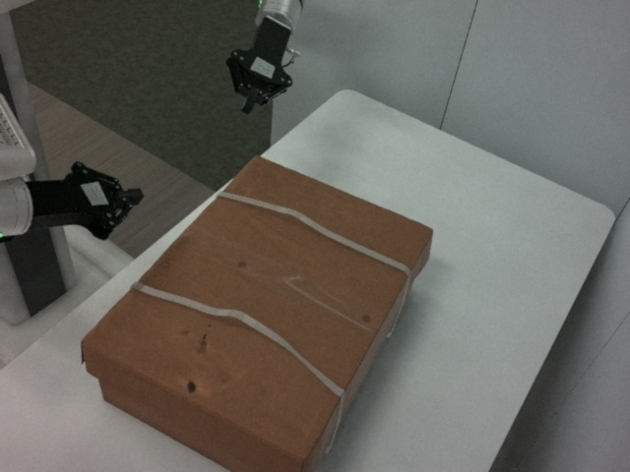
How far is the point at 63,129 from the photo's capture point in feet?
7.742

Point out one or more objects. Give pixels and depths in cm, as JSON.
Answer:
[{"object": "brown cardboard box", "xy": [255, 282], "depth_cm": 83.8}]

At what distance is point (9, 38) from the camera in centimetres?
103.7

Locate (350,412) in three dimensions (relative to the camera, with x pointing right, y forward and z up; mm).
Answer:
(48, 890, -235)

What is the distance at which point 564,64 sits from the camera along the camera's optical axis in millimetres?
1154

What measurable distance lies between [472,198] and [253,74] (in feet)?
1.683

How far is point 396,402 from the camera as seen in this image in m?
0.906

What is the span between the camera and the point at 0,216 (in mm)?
610

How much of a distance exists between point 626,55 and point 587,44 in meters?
0.067

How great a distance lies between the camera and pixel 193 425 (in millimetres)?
750

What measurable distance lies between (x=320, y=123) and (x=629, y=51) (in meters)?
0.555

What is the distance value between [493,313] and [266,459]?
1.529 feet

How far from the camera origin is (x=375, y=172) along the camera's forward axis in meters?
1.228

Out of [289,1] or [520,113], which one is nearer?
[289,1]

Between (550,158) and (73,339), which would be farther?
(550,158)

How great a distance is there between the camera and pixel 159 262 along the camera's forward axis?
33.34 inches

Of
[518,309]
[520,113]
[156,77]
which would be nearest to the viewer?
[518,309]

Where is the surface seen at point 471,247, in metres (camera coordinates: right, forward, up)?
(0.262, 1.120, -0.019)
